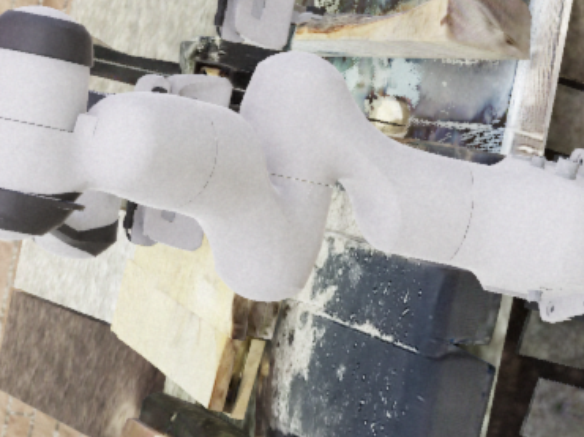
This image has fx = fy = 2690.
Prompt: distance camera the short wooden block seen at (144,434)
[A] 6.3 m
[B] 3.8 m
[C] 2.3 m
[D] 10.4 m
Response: B

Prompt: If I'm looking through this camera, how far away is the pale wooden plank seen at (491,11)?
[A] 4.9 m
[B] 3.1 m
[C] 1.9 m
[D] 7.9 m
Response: B

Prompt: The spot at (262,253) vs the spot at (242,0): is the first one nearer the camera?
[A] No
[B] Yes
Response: B

